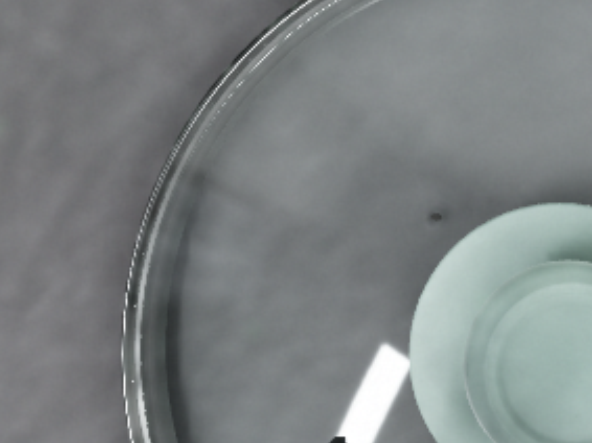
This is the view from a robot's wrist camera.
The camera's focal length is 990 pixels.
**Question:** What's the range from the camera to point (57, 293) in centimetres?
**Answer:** 20.2 cm.

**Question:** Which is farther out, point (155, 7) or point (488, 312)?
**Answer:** Point (155, 7).

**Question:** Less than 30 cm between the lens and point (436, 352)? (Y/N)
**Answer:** Y.

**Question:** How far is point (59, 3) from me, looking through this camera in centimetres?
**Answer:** 20.4 cm.

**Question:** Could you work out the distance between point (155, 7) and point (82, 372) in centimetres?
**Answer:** 7.1 cm.

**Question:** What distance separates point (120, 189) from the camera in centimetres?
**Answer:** 20.0 cm.

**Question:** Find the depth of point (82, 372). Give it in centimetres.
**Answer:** 20.0 cm.

